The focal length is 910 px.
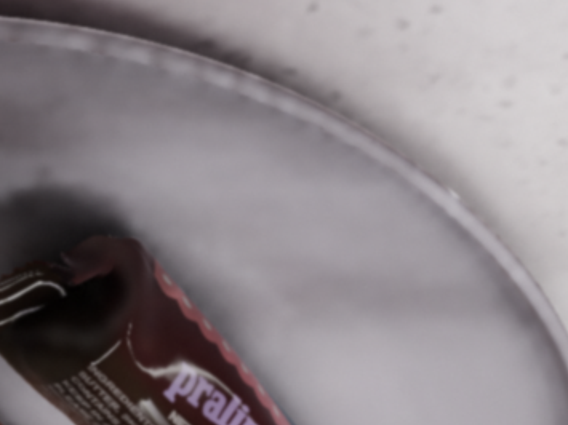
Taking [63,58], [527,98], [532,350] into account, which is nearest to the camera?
[63,58]

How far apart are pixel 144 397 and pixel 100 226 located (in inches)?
1.37

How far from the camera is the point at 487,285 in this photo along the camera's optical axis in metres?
0.184

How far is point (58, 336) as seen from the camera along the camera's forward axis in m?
0.161

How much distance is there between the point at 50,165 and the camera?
16.9 cm

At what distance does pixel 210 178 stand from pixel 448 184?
0.154ft

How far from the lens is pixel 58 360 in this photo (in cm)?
16.0

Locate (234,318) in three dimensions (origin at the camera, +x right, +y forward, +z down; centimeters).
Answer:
(-1.0, 19.1, 2.2)

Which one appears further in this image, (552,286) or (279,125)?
(552,286)

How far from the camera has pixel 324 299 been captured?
190 millimetres

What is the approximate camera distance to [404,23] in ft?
0.535

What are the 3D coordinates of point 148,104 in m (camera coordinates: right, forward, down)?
(-0.024, 0.160, -0.019)

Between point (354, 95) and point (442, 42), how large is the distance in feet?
0.059

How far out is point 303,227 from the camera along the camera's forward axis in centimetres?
17.9

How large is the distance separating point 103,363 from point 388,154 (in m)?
0.061

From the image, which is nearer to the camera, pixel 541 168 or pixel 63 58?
pixel 63 58

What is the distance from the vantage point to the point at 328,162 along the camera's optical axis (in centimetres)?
16.8
